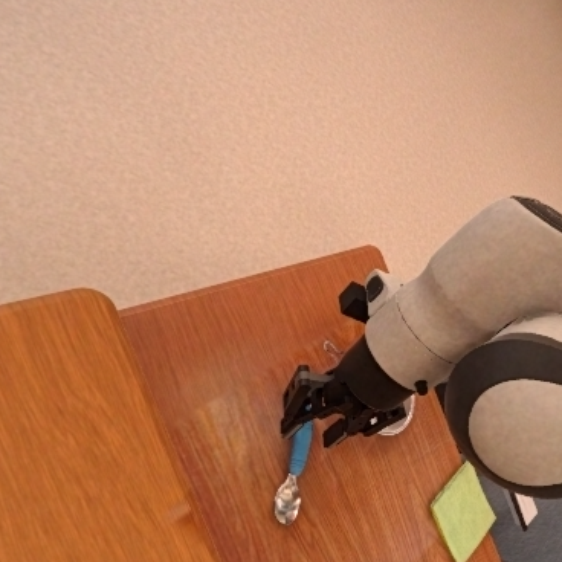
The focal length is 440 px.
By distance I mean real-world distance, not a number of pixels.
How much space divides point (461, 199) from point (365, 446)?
1613 mm

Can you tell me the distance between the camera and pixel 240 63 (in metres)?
1.506

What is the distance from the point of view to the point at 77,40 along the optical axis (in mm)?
1270

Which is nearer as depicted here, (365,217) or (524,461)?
(524,461)

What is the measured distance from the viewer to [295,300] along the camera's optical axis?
56.9 centimetres

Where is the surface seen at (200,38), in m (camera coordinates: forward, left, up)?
(1.460, 0.221, 0.709)

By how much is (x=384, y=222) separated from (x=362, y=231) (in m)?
0.120

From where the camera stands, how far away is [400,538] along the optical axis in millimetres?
528

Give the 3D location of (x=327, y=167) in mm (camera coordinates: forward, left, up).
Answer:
(1551, -169, 383)

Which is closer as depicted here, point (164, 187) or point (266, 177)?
point (164, 187)

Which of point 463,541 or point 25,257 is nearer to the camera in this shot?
point 463,541

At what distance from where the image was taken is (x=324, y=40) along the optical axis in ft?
5.703

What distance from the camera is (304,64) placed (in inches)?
64.83

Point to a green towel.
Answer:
(461, 495)

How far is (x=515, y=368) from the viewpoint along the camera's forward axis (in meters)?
0.220

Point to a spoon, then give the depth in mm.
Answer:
[284,510], 472 mm

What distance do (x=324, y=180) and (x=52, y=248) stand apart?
82.8 centimetres

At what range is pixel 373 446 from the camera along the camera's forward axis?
0.553 m

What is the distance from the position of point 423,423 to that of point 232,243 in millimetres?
822
